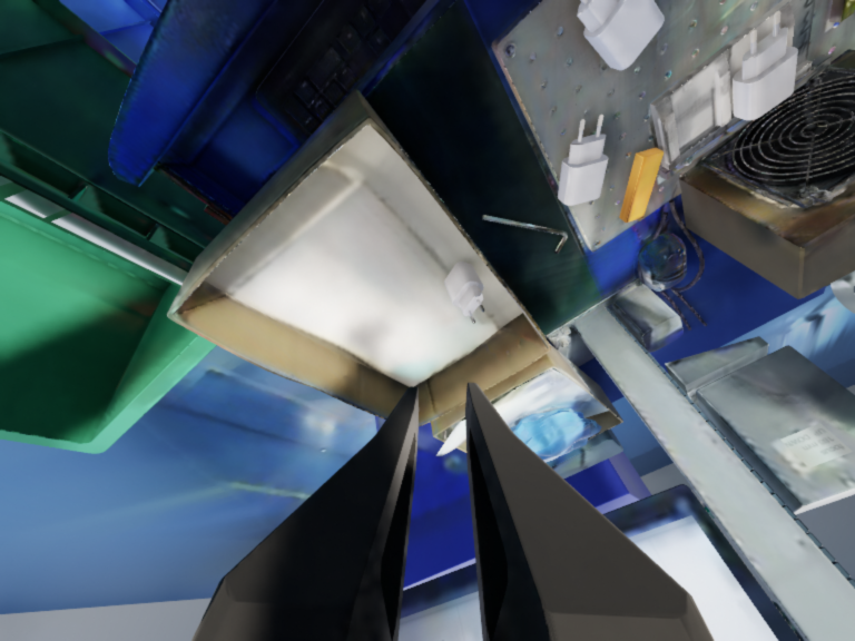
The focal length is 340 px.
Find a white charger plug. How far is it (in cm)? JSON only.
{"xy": [576, 175], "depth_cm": 33.4}
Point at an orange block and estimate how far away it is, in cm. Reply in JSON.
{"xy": [646, 176], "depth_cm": 36.9}
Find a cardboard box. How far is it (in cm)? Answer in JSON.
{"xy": [246, 342], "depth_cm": 34.2}
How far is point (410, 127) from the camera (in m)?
0.304
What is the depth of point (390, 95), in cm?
28.4
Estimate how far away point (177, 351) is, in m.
0.465
